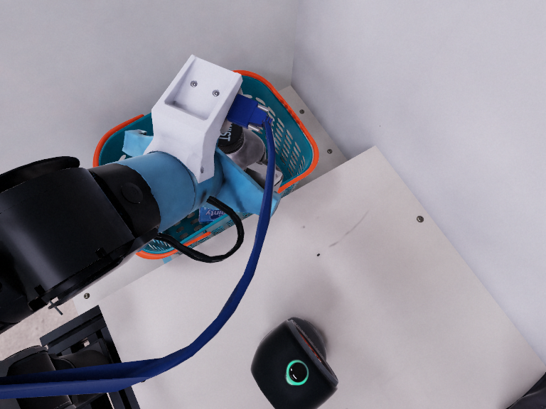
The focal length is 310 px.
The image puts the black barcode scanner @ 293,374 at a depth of three hundred sixty-three millimetres.
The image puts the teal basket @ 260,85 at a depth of six hundred twenty millimetres.
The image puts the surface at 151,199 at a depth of one hundred ninety-two millimetres.
